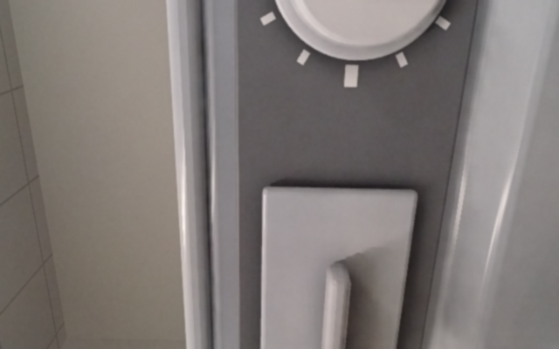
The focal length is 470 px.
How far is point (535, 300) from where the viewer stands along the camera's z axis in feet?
0.495

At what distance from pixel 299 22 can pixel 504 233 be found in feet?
0.285

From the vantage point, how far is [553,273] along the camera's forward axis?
147 mm

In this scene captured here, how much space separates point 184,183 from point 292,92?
0.149ft

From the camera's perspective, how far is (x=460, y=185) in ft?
0.510

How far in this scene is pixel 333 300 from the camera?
15.0cm

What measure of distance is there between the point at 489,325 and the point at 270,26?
117 millimetres

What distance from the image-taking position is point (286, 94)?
14.2 cm

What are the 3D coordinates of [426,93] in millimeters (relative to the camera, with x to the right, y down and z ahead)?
(44, -24, 142)

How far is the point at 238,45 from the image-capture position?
13.7 cm

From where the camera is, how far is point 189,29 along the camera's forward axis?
0.136m

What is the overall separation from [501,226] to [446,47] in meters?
0.056

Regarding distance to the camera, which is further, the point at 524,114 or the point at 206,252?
the point at 206,252

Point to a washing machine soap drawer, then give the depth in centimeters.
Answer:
(314, 255), 15.7 centimeters

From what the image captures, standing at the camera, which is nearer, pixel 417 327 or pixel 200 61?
pixel 200 61

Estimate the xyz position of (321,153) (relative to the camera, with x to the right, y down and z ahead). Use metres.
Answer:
(0.013, -0.006, 0.149)

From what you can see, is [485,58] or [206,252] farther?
[206,252]

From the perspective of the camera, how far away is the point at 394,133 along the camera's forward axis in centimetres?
14.6
